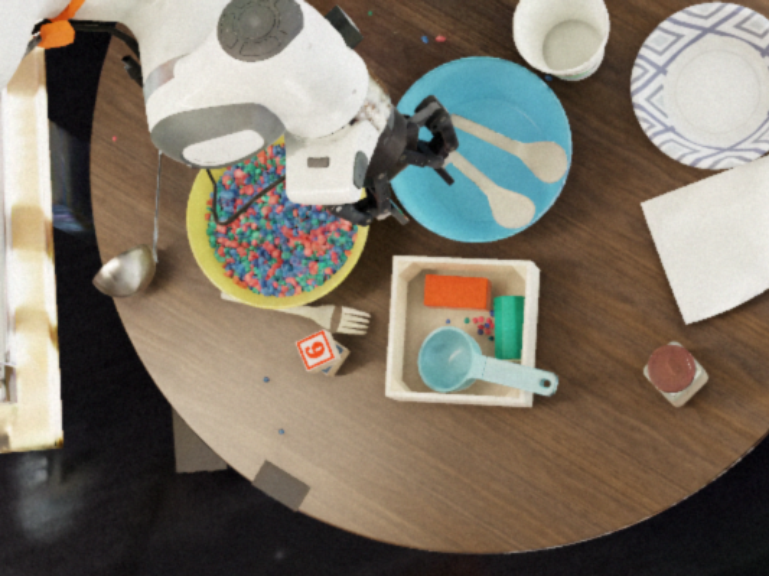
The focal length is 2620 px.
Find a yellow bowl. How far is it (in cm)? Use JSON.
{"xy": [201, 249], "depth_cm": 248.1}
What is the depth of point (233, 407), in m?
2.519
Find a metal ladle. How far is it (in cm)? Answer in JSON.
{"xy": [134, 262], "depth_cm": 248.7}
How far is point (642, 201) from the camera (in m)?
2.484
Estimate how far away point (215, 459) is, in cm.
347.4
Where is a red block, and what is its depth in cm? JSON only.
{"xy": [460, 296], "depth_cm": 246.3}
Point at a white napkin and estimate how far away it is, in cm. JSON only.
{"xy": [723, 225], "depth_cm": 246.5}
